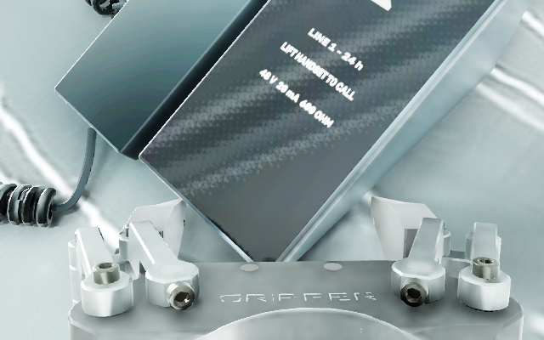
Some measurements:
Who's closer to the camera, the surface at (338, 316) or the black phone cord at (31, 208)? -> The surface at (338, 316)
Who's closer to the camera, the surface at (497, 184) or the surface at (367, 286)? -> The surface at (367, 286)
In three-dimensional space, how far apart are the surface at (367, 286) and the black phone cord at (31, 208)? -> 5.9 inches
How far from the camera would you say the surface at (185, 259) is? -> 9.1 inches
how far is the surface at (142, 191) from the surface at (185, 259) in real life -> 1.4 inches
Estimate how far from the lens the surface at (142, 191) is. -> 9.7 inches
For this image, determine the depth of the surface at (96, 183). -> 9.8 inches
